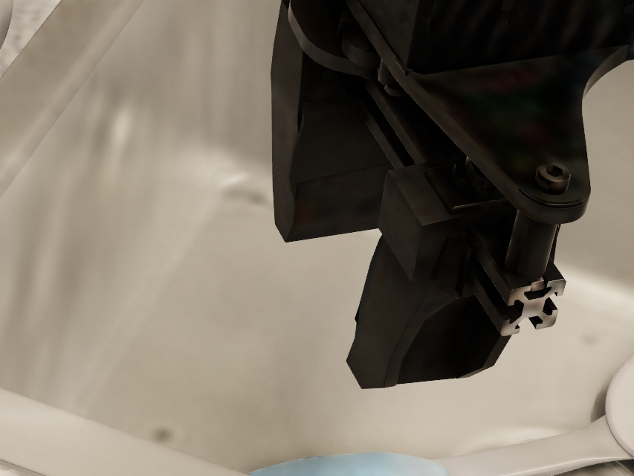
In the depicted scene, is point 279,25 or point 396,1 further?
point 279,25

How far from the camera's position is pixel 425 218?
353 mm

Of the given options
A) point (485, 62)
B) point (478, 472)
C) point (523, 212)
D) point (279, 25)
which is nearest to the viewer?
point (523, 212)

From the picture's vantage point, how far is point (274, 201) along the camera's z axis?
41.8cm

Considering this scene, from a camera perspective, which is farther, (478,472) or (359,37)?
(478,472)

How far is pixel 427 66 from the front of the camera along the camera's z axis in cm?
35.4

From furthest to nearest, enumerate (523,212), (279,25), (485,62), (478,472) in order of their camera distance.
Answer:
(478,472), (279,25), (485,62), (523,212)

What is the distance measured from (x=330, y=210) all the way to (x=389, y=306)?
1.75 inches

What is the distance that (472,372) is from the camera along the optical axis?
392 mm

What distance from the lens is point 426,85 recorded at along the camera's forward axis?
0.353 metres

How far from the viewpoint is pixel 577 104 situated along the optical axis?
35.4 cm

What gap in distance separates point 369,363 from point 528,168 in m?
0.062

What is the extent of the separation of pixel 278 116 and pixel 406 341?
0.189 ft

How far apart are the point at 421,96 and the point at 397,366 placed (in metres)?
0.052

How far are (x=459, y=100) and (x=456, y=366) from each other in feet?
0.211

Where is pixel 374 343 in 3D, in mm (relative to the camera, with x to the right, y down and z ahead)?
(10, 19, 381)

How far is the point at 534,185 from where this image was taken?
0.337m

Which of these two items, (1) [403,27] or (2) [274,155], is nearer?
(1) [403,27]

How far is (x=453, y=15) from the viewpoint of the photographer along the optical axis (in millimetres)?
349

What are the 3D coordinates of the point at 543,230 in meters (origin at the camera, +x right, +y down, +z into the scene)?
(0.036, -0.001, 0.340)

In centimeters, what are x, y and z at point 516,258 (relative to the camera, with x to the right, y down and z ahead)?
(3.2, 0.3, 34.5)

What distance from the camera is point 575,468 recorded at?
1.501ft
